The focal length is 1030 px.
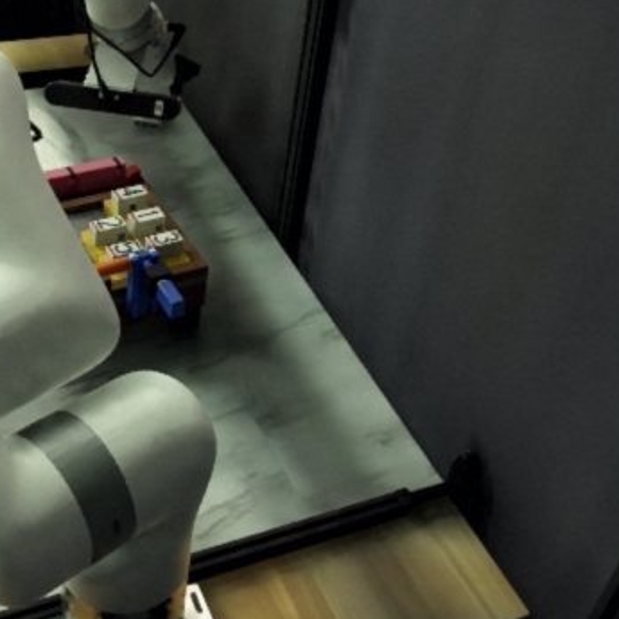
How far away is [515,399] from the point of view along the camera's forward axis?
3.251 feet

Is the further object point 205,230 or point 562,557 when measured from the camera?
point 205,230

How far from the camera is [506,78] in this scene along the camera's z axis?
91.1 centimetres

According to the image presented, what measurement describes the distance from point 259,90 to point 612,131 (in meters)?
0.687

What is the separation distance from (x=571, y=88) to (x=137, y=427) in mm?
451

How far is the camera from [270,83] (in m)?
1.365

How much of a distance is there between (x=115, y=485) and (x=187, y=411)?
0.233 ft

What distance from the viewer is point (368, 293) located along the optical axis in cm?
122.3

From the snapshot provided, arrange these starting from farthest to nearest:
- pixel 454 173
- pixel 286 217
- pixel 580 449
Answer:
pixel 286 217 → pixel 454 173 → pixel 580 449

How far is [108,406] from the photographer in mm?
651

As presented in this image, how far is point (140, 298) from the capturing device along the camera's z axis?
1.120m

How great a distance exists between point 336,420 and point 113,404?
51.4 centimetres

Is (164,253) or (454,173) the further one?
(164,253)

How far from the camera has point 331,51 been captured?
3.872ft

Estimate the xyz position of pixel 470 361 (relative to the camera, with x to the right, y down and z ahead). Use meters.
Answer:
(0.163, 0.053, 1.050)

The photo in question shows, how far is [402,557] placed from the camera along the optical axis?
1.015m

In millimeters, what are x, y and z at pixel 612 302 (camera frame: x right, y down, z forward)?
(245, -6, 843)

